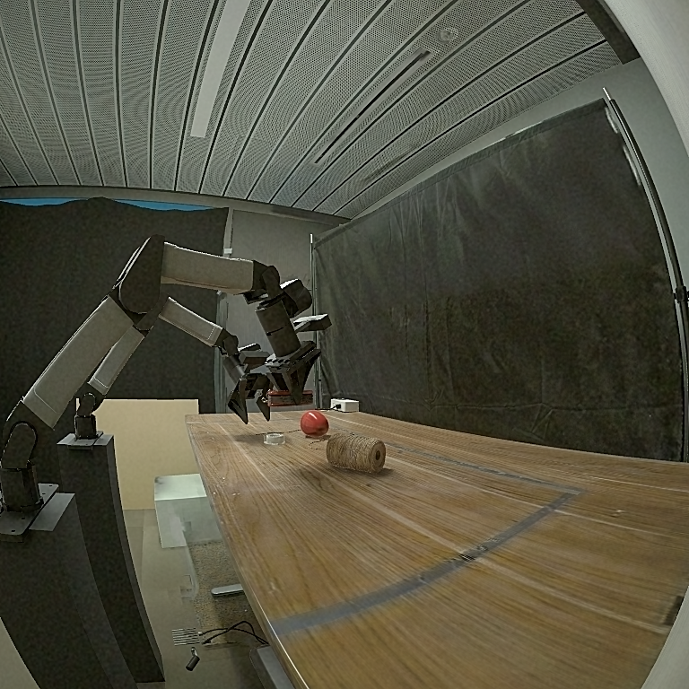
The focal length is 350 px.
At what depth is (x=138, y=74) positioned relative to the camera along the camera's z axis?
3.626 ft

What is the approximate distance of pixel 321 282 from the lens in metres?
1.78

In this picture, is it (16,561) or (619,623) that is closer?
(619,623)

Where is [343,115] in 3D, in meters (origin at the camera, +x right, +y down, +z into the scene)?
(-0.007, -1.250, 1.629)

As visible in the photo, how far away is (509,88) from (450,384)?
1.50m

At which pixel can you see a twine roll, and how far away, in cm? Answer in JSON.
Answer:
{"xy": [370, 457], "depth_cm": 60.9}

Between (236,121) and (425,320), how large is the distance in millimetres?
1540

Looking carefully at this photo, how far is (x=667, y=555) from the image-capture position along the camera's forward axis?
0.660ft

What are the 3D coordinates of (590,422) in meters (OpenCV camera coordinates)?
(0.570, 0.180, 0.658)

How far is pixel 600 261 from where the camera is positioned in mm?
654

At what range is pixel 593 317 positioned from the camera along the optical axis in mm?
670

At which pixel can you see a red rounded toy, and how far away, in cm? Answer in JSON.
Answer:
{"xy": [313, 420], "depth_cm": 95.5}

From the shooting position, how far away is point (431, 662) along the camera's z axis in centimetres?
16.3

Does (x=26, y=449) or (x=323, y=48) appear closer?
(x=26, y=449)

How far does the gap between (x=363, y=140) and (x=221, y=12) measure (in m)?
1.18

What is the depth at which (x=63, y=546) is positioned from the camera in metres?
0.30

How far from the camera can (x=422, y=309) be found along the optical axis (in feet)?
3.77

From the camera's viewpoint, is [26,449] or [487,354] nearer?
[26,449]

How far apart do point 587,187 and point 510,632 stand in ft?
3.01
